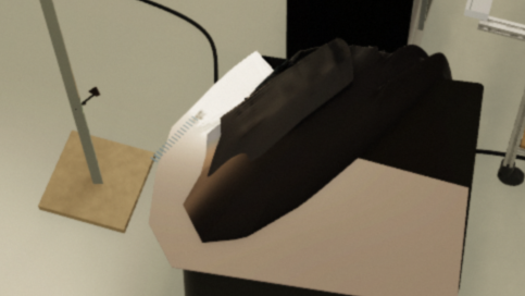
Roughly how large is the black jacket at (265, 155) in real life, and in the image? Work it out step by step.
Actual size ~ 43.2 cm
Endpoints: (190, 219), (387, 53)
Size in pixels = sqrt((387 - 190)**2 + (219 - 53)**2) = 258 px
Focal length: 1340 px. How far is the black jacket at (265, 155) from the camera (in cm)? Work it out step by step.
Depth = focal length * actual size / size in pixels = 1340 * 43.2 / 258 = 224.4 cm
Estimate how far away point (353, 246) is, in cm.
208.2
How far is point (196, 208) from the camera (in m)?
2.096
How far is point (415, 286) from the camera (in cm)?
205.1
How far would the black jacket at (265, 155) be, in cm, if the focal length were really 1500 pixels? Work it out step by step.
Depth = focal length * actual size / size in pixels = 1500 * 43.2 / 258 = 251.2 cm
